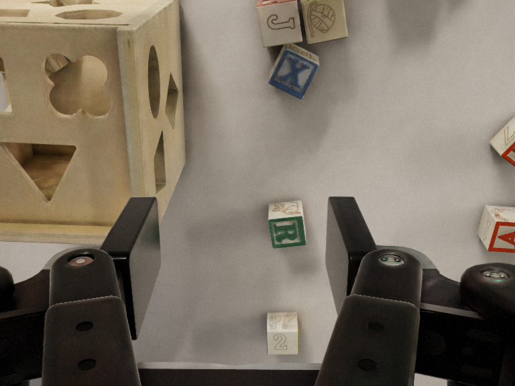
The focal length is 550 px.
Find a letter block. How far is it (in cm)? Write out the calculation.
Position in the image: (279, 16)
Edge pixels: (258, 24), (299, 18)
Span in the image = √((299 − 258)² + (24 − 18)²) = 41 px
Real span ≈ 3.0 cm
Distance = focal length × real span / span in the image = 550 × 3.0 / 41 = 40.2 cm
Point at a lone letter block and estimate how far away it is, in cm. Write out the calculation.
Position in the image: (284, 224)
Edge pixels: (284, 201), (289, 246)
Span in the image = √((289 − 284)² + (246 − 201)²) = 45 px
Real span ≈ 4.1 cm
Distance = focal length × real span / span in the image = 550 × 4.1 / 45 = 50.1 cm
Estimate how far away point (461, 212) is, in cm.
49.9
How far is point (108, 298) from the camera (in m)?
0.088
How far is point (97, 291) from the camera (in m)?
0.097
